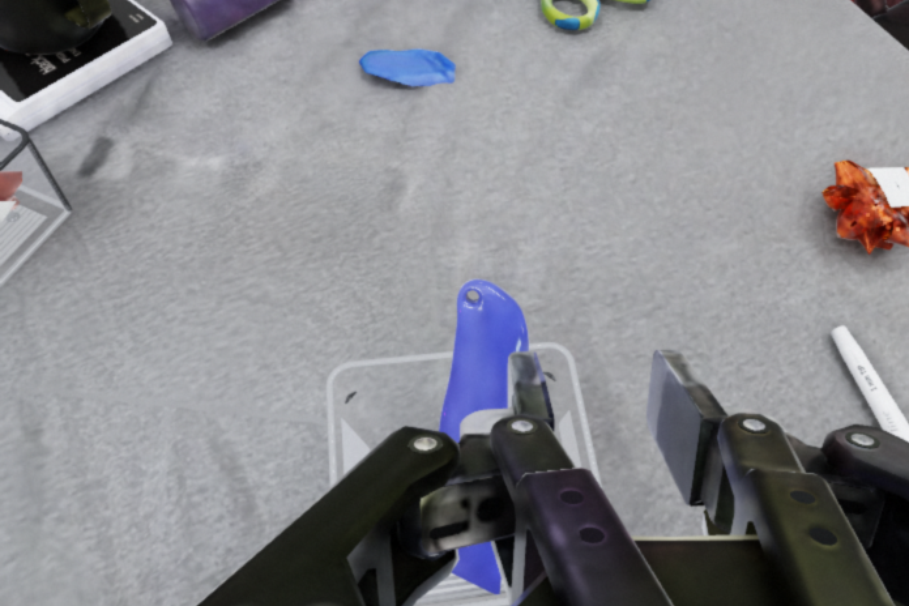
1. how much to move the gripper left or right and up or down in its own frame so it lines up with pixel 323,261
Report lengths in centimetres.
left 11.7cm; down 2.4cm
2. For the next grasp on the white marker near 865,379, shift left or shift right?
right
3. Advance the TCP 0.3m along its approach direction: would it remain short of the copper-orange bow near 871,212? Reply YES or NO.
NO
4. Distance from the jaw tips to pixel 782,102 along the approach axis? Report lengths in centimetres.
approximately 33.5cm
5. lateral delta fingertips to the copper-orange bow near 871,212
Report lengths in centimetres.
right 19.0cm
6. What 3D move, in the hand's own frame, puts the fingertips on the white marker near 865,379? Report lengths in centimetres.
right 18.0cm; down 7.7cm; forward 16.3cm
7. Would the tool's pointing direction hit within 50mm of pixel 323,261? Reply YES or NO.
NO
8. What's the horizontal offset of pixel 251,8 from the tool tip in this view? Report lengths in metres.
left 0.177m
